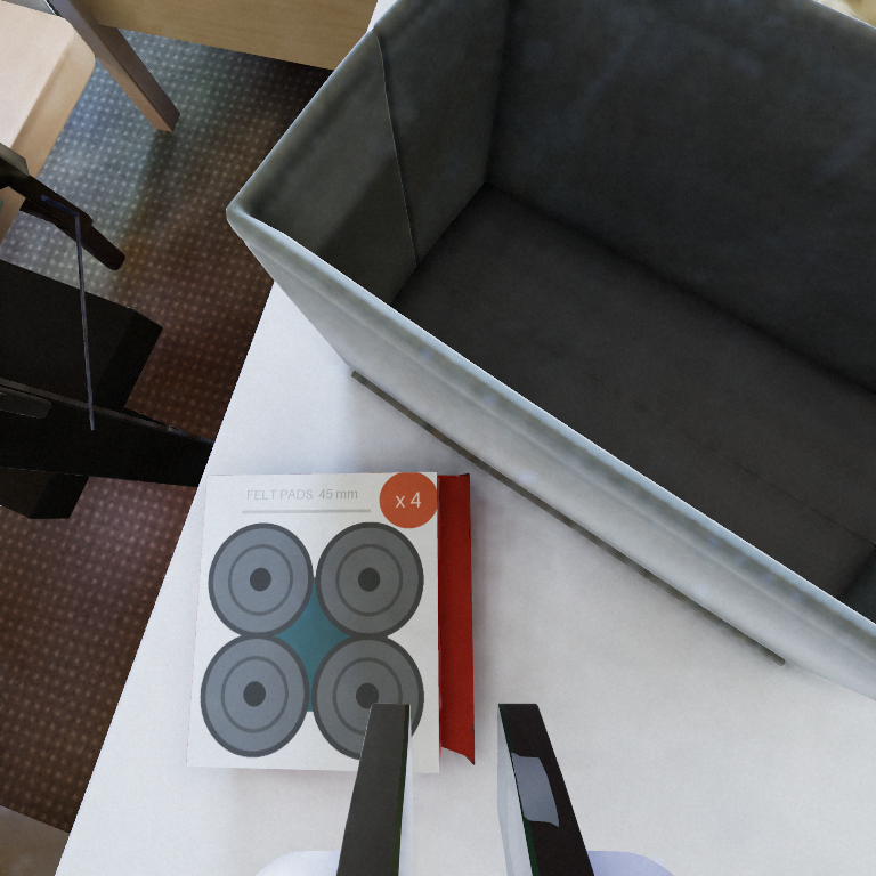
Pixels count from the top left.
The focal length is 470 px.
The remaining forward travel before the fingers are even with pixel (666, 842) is 12.3cm.
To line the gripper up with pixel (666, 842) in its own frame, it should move 10.2cm right and 13.0cm down.
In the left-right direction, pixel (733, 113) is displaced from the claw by 10.3cm right.
